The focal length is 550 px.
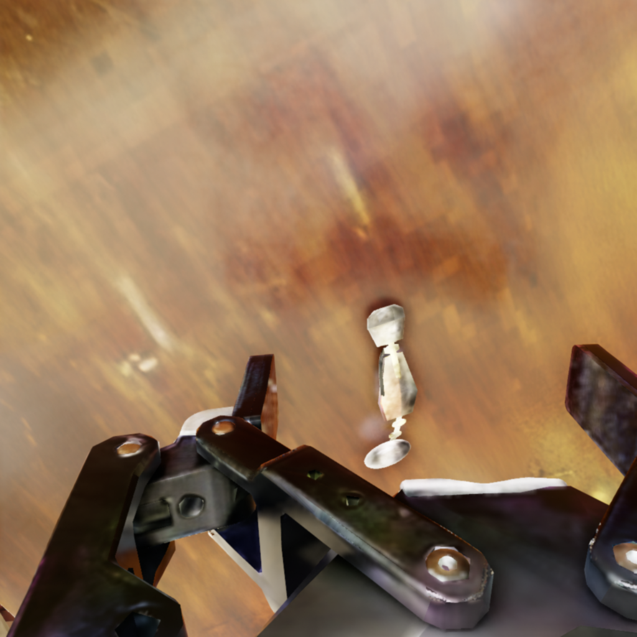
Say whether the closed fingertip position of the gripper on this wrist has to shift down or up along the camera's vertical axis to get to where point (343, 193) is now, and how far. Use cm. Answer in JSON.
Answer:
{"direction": "up", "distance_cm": 5.7}

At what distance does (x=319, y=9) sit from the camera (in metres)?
0.170

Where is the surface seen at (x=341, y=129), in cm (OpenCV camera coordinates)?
(0.8, -6.3, 18.2)

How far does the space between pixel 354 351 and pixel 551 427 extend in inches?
3.40

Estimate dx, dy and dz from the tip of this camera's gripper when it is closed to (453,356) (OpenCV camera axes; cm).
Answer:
(2.1, 0.1, 3.5)

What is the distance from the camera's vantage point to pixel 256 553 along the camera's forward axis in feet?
0.367

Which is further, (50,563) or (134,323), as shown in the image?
(134,323)

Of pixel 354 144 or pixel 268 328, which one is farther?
pixel 268 328

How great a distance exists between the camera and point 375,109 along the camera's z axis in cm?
18.0

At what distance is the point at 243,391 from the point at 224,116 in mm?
96

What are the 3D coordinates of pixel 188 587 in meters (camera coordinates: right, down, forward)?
(-0.059, 0.122, 0.249)

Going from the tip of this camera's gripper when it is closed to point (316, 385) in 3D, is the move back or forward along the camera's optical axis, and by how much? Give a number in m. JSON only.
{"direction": "forward", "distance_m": 0.040}

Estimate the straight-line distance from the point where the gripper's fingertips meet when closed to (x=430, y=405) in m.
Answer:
0.049

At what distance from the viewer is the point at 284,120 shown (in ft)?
0.594

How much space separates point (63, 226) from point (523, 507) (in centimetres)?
17.3

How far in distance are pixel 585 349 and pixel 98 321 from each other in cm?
16.6

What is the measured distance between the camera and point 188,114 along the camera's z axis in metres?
0.180

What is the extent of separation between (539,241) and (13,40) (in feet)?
0.611

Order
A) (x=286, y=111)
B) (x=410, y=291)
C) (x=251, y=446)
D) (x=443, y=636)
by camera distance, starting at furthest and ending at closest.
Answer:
(x=410, y=291)
(x=286, y=111)
(x=251, y=446)
(x=443, y=636)

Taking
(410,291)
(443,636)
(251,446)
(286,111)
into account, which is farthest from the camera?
(410,291)

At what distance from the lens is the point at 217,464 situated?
0.356ft

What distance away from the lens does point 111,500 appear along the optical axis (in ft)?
0.310

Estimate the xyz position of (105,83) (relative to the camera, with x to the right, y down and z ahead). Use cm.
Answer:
(-6.9, -7.6, 17.7)

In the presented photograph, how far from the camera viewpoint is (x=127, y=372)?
21.2 cm

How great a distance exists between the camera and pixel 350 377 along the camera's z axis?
0.213 m

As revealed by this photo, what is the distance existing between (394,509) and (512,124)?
0.474 feet

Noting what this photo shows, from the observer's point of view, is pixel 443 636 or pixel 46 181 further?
pixel 46 181
